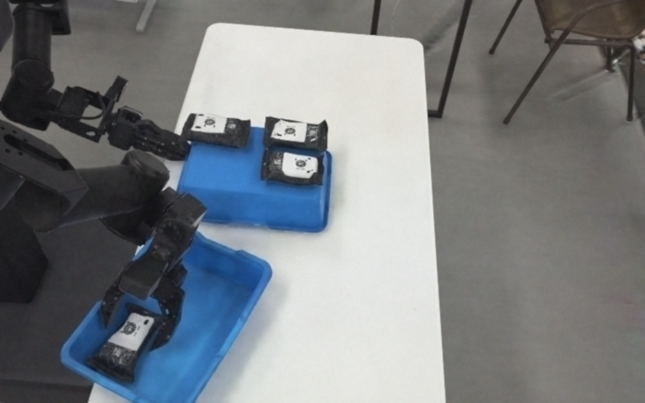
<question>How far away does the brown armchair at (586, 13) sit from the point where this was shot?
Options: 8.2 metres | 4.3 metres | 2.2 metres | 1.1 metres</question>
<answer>2.2 metres</answer>
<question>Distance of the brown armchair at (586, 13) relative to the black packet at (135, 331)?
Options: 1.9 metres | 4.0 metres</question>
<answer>1.9 metres</answer>
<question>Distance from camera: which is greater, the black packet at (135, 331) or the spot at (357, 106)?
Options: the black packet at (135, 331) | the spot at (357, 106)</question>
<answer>the spot at (357, 106)</answer>
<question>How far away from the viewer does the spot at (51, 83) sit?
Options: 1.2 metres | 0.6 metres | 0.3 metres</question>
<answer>1.2 metres</answer>
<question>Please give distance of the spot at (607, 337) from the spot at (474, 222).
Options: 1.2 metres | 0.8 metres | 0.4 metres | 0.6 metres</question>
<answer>0.6 metres</answer>
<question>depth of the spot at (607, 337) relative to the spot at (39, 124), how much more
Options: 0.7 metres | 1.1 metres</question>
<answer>0.7 metres</answer>
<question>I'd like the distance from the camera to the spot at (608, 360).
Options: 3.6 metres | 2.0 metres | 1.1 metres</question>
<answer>2.0 metres</answer>
